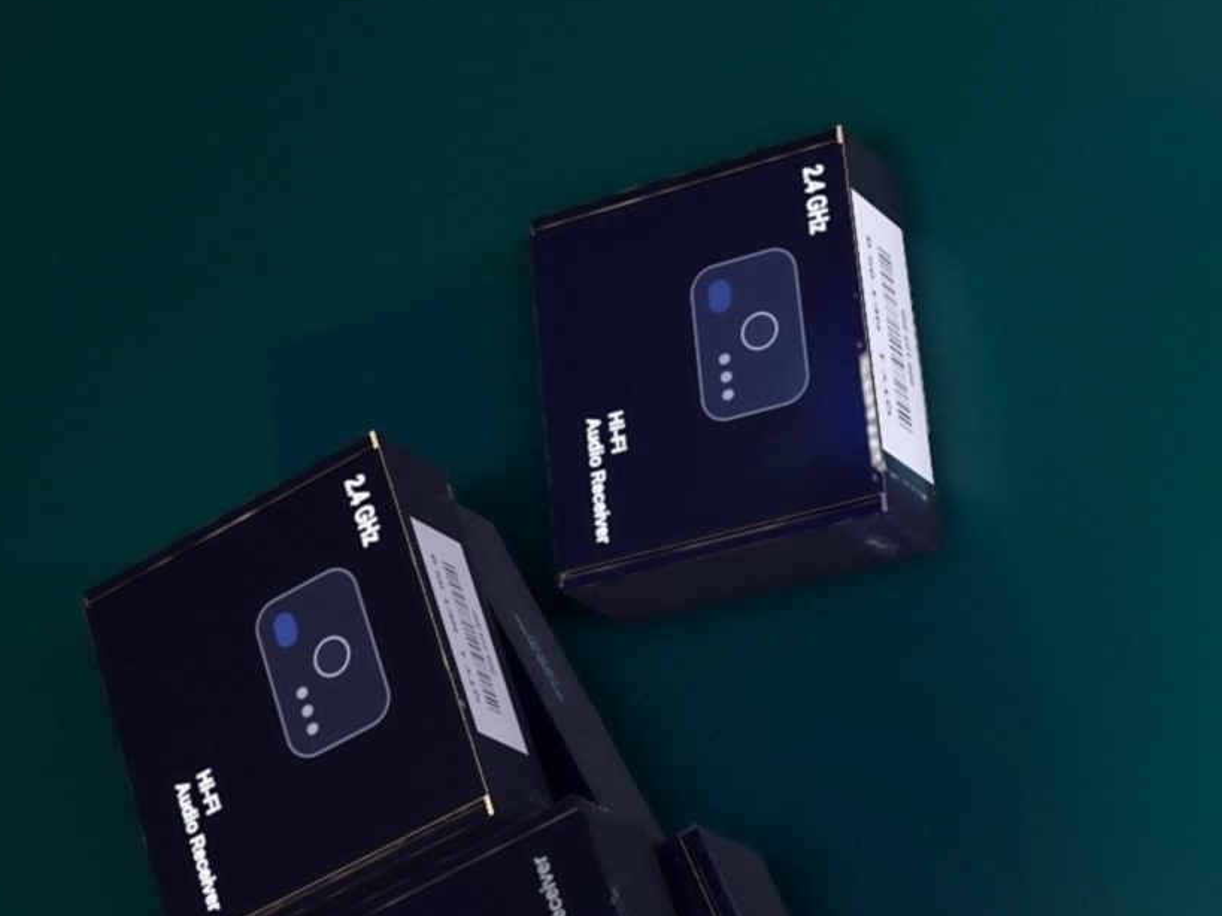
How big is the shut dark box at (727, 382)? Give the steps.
Physical size ≈ 11.3 cm
Endpoints: (700, 167), (754, 595)
Apparent size = √((754 - 700)² + (595 - 167)²) = 431 px
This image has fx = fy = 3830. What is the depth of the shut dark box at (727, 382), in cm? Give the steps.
Depth = focal length · physical size / apparent size = 3830 · 11.3 / 431 = 100.4 cm
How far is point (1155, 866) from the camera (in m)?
0.917
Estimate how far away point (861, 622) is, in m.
0.979
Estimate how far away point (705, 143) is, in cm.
105.0
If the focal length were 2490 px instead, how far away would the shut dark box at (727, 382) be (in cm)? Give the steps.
Depth = focal length · physical size / apparent size = 2490 · 11.3 / 431 = 65.3 cm
